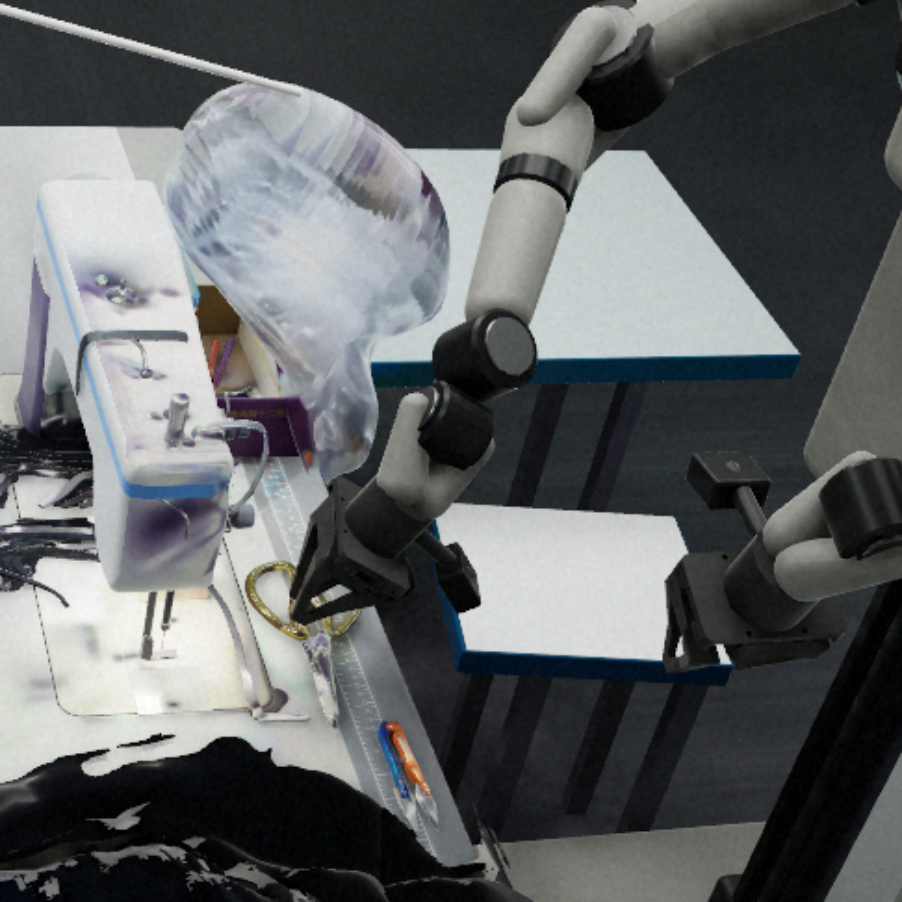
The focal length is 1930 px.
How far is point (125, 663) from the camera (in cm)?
158.1
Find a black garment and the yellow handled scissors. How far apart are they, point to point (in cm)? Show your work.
Black garment: pixel (277, 824), depth ≈ 145.1 cm
Yellow handled scissors: pixel (325, 689), depth ≈ 157.7 cm
Offset across the image ≈ 10.8 cm
Depth offset = 157.7 - 145.1 = 12.6 cm
Total distance = √(offset across the image² + depth offset²) = √(10.8² + 12.6²) = 16.6 cm
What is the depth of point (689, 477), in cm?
130.8
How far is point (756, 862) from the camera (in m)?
2.04
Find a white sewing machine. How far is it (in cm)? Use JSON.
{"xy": [136, 605], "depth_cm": 163.7}
